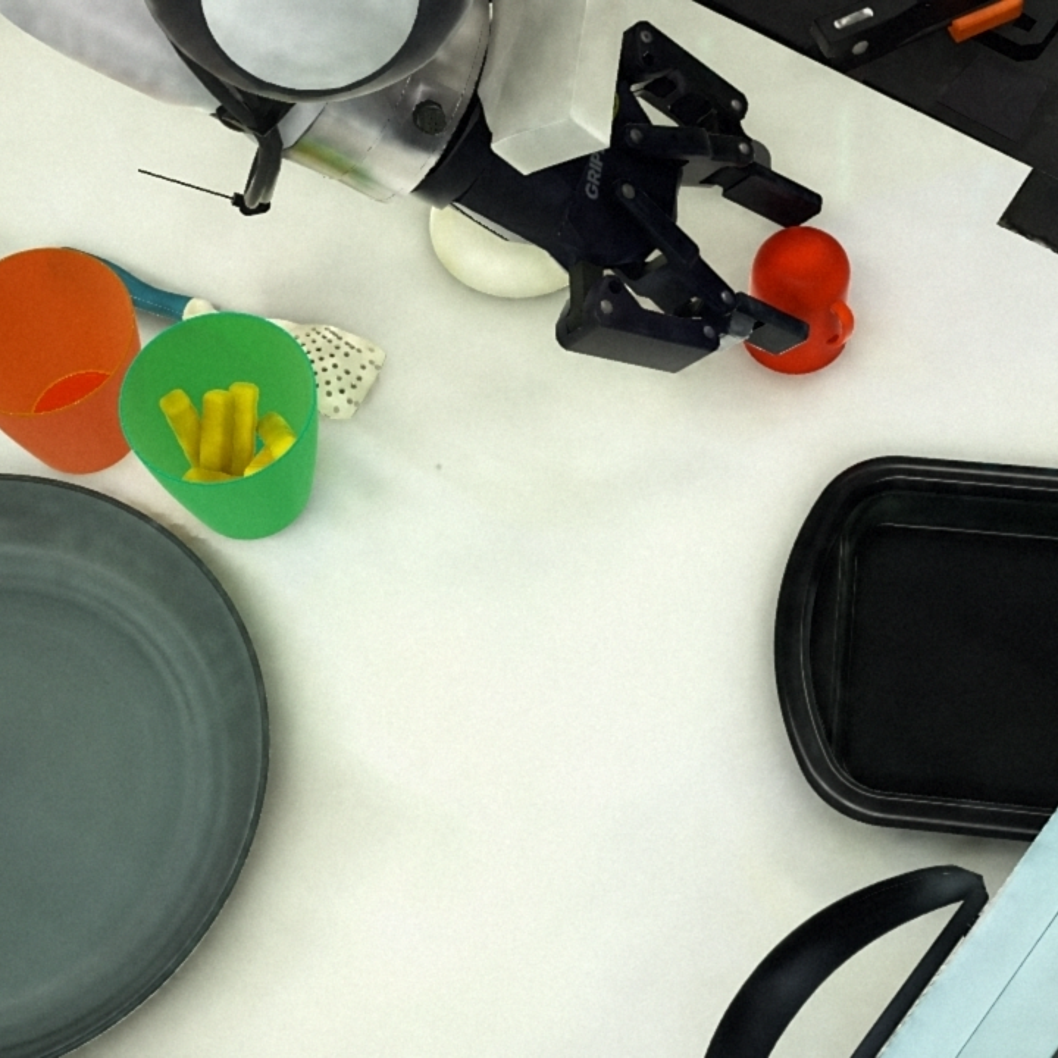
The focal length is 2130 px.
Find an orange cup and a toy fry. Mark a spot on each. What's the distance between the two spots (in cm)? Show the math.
Orange cup: pixel (62, 318), depth ≈ 89.7 cm
Toy fry: pixel (212, 440), depth ≈ 86.4 cm
Gap in the image plane ≈ 8.6 cm
Depth gap = 89.7 − 86.4 = 3.3 cm
Distance = √(gap in the image plane² + depth gap²) = √(8.6² + 3.3²) = 9.2 cm
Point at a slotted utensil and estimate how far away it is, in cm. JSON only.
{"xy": [346, 415], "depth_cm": 90.6}
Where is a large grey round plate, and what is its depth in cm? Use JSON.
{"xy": [72, 717], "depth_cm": 84.9}
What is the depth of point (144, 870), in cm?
81.8
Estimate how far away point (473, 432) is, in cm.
90.0
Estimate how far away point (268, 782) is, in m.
0.839
